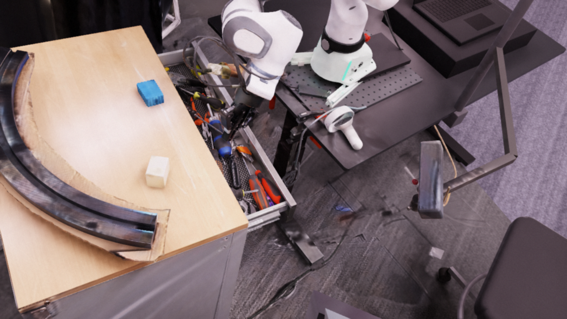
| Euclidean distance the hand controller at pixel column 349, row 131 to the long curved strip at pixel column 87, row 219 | 0.8 m |
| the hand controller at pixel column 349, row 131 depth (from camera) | 1.4 m |
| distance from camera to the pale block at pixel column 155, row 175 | 1.0 m |
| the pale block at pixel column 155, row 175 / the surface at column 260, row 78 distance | 0.3 m |
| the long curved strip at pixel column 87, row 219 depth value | 0.9 m |
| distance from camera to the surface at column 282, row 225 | 2.0 m |
